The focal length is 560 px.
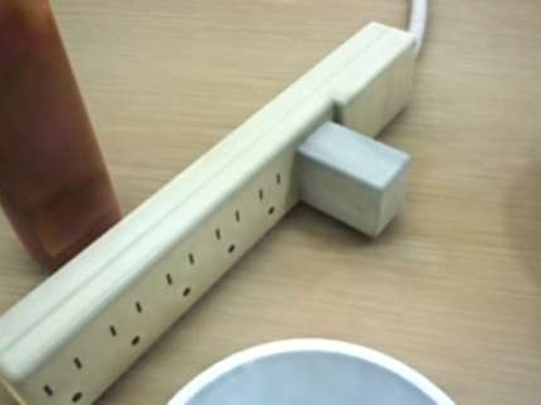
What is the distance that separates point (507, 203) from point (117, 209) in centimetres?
19.2

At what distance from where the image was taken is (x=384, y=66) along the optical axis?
0.292 metres

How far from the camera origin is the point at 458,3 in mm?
428

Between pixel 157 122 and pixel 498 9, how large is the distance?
268 mm

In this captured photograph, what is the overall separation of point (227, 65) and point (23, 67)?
20.6cm

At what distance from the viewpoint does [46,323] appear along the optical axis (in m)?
0.191

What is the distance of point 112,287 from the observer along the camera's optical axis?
0.658 feet

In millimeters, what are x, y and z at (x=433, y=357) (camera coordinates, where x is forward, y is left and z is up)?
(226, -66, -63)

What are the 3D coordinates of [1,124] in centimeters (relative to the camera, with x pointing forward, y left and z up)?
(20.0, 9.5, 2.8)

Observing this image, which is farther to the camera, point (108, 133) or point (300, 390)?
point (108, 133)

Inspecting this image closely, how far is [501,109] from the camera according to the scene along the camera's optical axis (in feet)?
1.101

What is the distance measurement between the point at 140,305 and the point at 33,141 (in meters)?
0.073

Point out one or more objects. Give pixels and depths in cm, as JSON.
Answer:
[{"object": "white power strip", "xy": [259, 171], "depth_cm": 24.4}, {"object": "grey charger plug", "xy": [370, 189], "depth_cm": 24.3}]

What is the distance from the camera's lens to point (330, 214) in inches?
10.75

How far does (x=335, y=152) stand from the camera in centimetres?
25.6

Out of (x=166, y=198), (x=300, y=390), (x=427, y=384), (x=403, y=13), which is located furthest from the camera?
(x=403, y=13)

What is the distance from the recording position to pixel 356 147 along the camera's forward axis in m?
0.257
